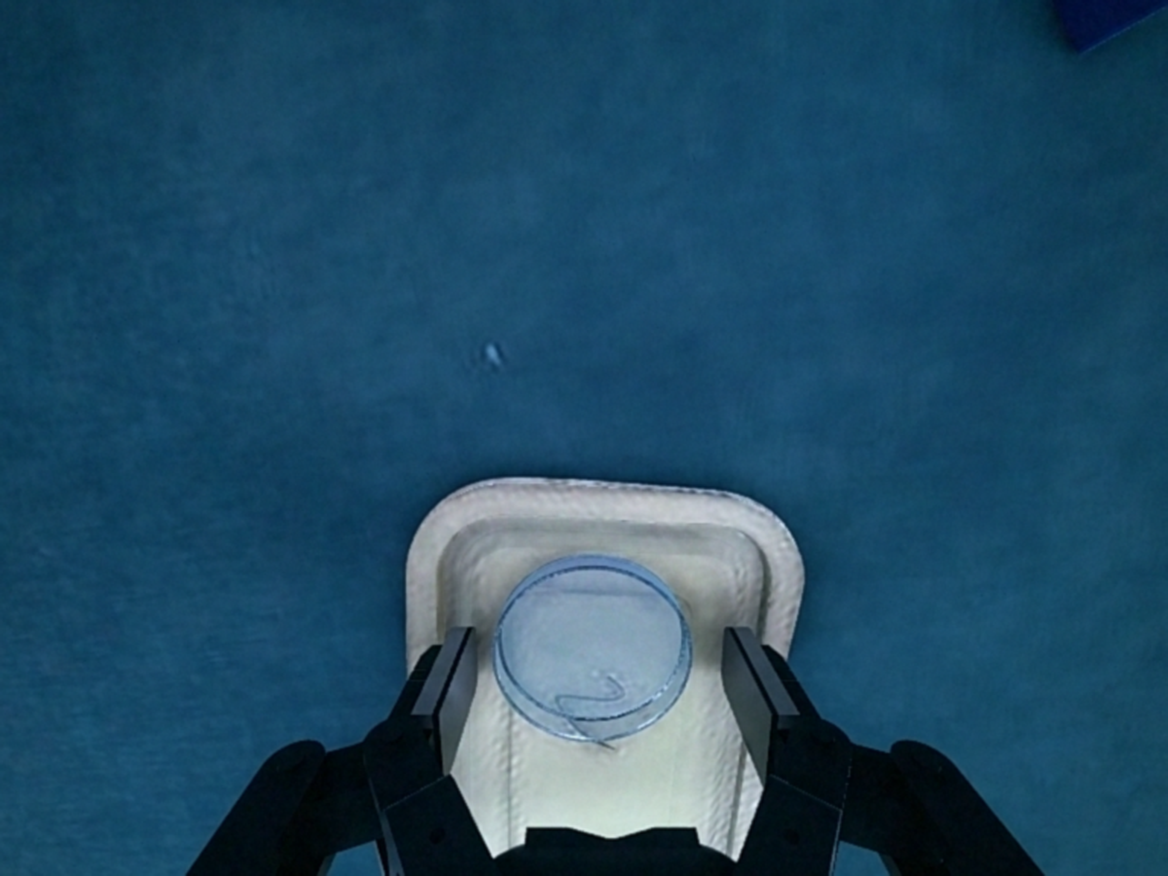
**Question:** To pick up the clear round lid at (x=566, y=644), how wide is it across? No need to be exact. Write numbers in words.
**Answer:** Six centimetres.

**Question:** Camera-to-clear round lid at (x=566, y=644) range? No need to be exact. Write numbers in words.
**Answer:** Fifteen centimetres.

